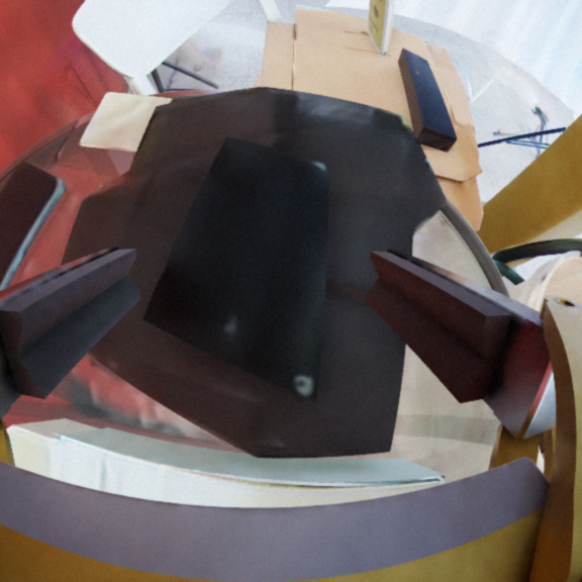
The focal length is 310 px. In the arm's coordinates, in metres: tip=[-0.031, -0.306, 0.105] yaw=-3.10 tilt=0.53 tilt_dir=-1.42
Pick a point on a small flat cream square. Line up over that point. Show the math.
Small flat cream square: pixel (121, 116)
Where the gripper would land: (254, 269)
Offset right in the picture: about -0.117 m
Offset up in the picture: about 0.154 m
Picture right, in the arm's axes = (cos(yaw), sin(yaw)) = (cos(-3.10), sin(-3.10)) = (-0.999, -0.042)
Picture up, in the arm's axes = (-sin(yaw), cos(yaw)) = (0.042, -0.999)
Move = offset right * picture right + offset up * picture up = -0.117 * (-0.999, -0.042) + 0.154 * (0.042, -0.999) = (0.123, -0.149) m
Target = tip + move = (-0.031, -0.306) + (0.123, -0.149) = (0.092, -0.455) m
Distance to move = sqrt(0.123^2 + (-0.149)^2) = 0.193 m
Lined up before moving (within 0.02 m)? 0.193 >= 0.02, so no
